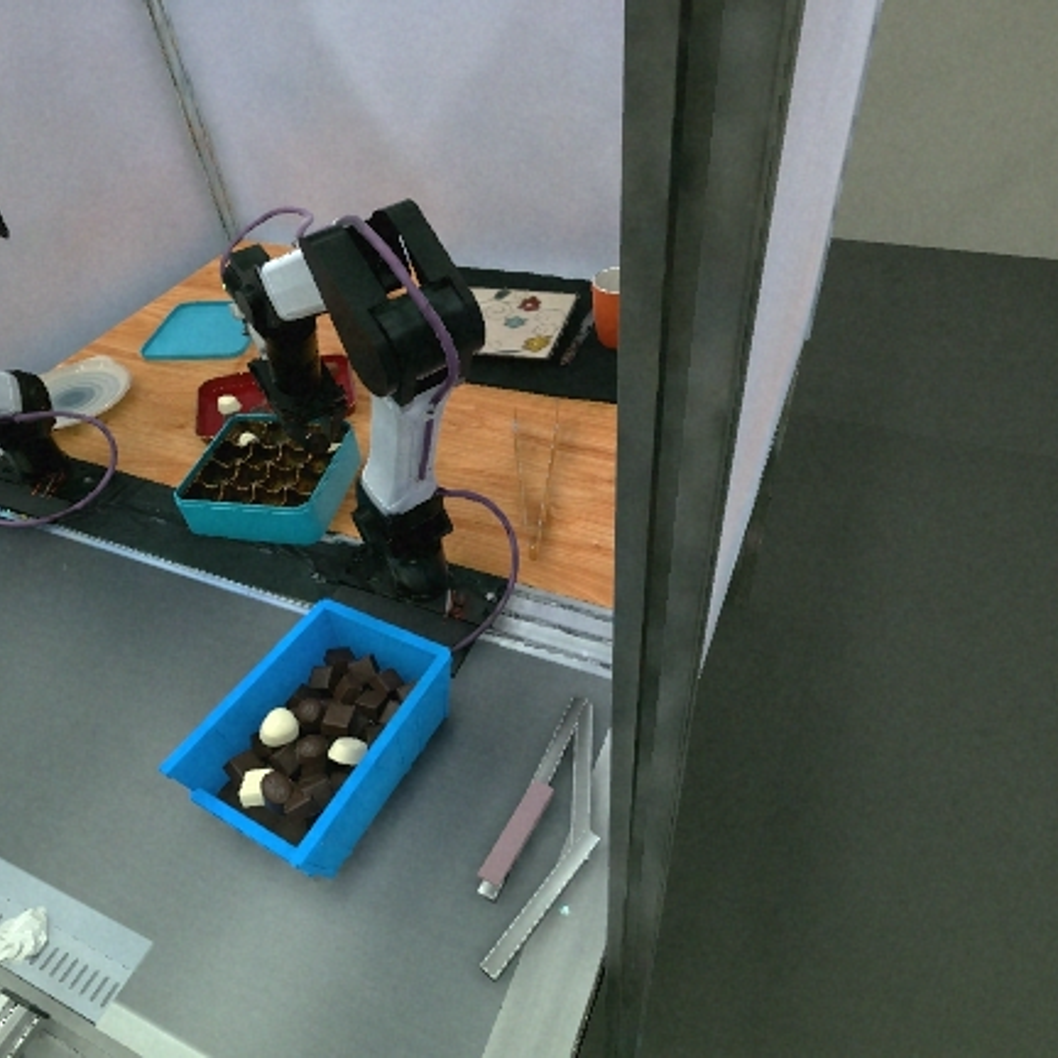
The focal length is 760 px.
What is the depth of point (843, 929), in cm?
127.9
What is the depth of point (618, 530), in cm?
24.0
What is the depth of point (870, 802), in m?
1.430
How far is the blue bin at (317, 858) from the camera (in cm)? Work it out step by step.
Real size ≈ 20.7 cm
Opposite edges: (240, 832), (386, 624)
Size in the image = √((386 - 240)² + (832 - 624)²) = 254 px
Distance = focal length · real size / size in the image = 760 · 20.7 / 254 = 61.9 cm
